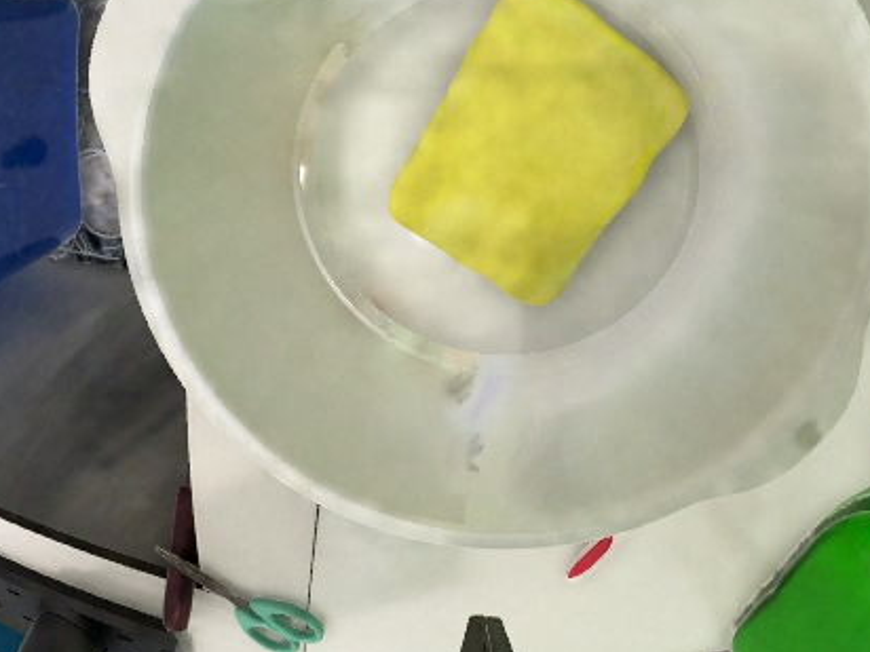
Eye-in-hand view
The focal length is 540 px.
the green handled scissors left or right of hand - Left.
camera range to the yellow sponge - 0.150 m.
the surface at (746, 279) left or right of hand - Right.
